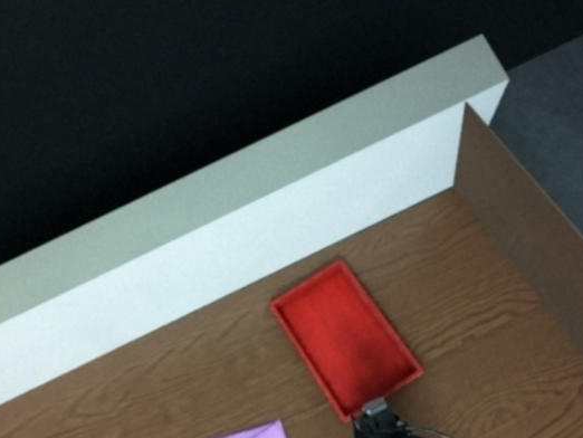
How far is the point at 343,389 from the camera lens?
3.500ft

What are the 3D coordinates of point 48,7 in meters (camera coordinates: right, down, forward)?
(-0.559, -0.483, 1.114)

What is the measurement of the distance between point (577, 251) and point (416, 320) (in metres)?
0.387

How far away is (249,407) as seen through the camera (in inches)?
42.21

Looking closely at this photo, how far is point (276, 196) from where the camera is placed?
2.969 ft

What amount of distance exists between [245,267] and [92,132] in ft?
2.369

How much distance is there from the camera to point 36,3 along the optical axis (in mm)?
1095

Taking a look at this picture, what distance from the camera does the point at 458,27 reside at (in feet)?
6.173

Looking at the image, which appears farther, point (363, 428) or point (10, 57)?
point (10, 57)

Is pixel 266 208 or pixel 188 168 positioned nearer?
pixel 266 208

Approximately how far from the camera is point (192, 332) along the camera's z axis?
1.162 m

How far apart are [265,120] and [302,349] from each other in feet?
3.155

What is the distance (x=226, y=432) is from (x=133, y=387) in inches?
10.09

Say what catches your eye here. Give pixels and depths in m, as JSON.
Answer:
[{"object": "box", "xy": [346, 355], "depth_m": 1.099}]

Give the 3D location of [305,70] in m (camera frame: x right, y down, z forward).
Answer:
(0.043, -0.496, 1.687)

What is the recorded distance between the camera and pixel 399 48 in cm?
182.3

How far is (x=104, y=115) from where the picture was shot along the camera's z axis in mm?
1436

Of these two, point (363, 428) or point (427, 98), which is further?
point (427, 98)
